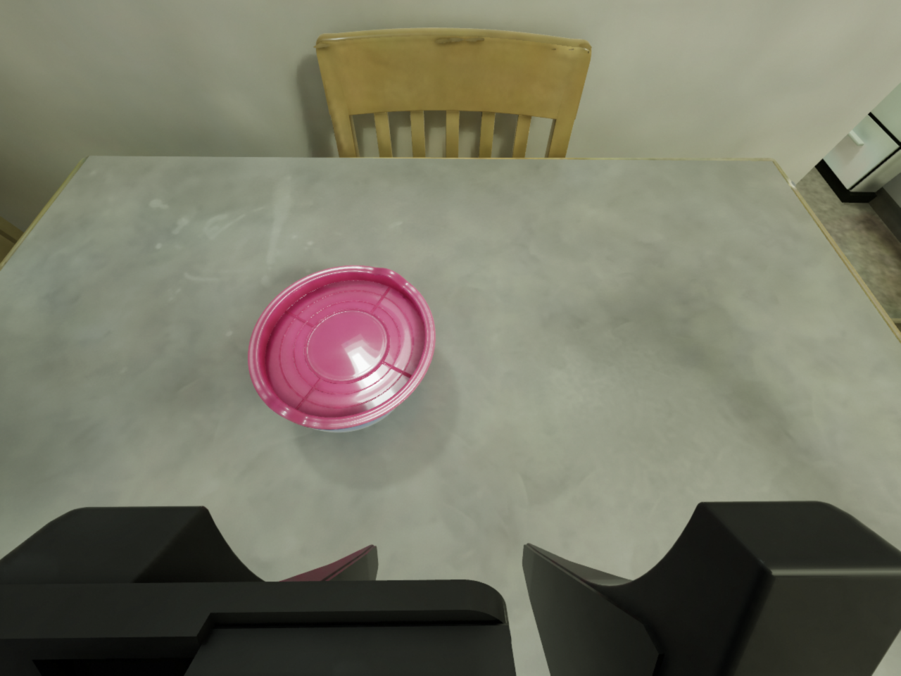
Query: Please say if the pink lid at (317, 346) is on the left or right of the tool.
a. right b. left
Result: b
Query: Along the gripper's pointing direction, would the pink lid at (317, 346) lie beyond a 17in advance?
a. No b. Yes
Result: a
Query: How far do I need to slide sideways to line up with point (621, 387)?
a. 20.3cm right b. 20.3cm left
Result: a
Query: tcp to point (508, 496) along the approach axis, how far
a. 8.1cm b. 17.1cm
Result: b
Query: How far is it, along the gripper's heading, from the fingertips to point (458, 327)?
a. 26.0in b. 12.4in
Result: b
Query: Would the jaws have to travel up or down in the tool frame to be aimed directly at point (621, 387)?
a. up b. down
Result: b
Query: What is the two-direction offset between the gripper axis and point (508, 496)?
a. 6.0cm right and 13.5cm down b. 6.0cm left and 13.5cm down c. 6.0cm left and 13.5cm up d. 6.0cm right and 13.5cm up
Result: a
